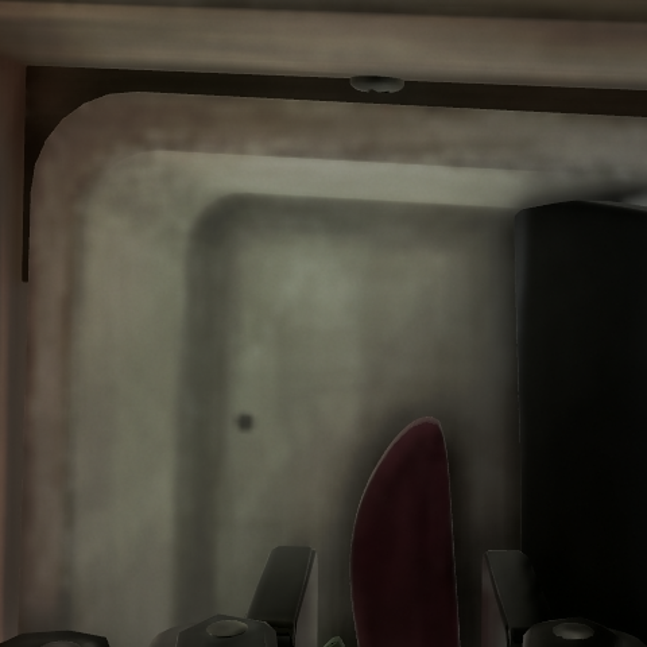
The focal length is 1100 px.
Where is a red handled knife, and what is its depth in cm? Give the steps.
Position in the image: (421, 565)
Edge pixels: (352, 537), (452, 531)
Apparent span = √((452 - 352)² + (537 - 531)²) = 100 px
Actual span ≈ 1.6 cm
Depth = focal length × actual span / apparent span = 1100 × 1.6 / 100 = 17.6 cm
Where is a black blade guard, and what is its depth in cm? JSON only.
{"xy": [609, 531], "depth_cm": 16.0}
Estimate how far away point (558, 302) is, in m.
0.170
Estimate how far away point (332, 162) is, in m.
0.146
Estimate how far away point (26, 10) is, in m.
0.108
